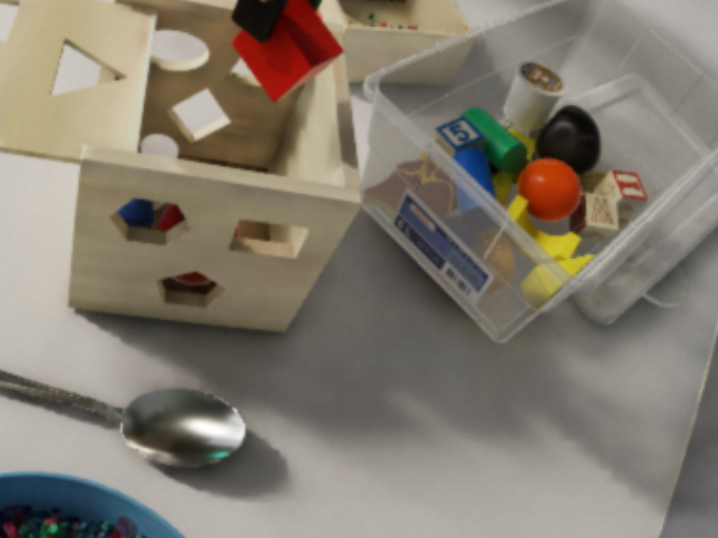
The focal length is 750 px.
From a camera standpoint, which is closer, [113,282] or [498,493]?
[113,282]

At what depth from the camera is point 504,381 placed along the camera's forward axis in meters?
0.524

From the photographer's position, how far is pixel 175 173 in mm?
340

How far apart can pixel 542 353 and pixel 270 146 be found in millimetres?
252

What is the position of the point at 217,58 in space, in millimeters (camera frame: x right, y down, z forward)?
(-89, -130, 448)

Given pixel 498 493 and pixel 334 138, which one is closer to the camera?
pixel 334 138

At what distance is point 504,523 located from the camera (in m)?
0.463

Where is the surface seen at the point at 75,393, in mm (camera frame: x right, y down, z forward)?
(-159, 71, 398)

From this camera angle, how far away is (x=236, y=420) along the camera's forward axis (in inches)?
16.25

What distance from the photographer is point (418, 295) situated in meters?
0.539

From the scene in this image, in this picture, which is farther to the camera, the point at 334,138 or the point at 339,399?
the point at 339,399

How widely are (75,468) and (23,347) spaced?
0.079 meters

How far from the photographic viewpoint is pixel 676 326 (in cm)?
62.3

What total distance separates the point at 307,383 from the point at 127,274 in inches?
5.26

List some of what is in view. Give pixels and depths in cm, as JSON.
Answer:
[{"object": "metal spoon", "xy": [167, 422], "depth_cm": 41.8}, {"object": "red block", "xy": [301, 39], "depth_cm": 34.1}, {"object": "wooden shape sorter cube", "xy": [265, 148], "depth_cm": 52.4}, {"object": "blue bowl", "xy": [23, 487], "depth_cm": 31.8}]

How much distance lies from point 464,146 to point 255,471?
294 millimetres

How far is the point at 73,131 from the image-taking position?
345mm

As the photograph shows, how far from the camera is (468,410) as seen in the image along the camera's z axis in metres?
0.500
